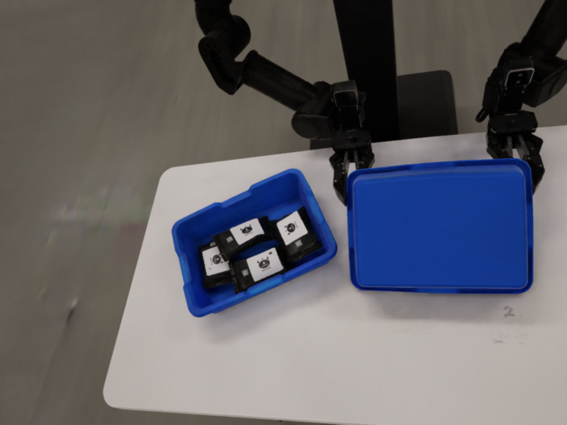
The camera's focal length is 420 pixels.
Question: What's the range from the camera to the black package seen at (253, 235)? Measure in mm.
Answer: 910

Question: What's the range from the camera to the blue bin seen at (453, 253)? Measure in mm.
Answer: 709

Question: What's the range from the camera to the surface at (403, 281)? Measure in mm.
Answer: 736

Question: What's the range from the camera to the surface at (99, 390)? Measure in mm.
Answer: 1698

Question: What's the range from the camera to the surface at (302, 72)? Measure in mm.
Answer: 2310

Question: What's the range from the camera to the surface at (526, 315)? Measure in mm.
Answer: 738

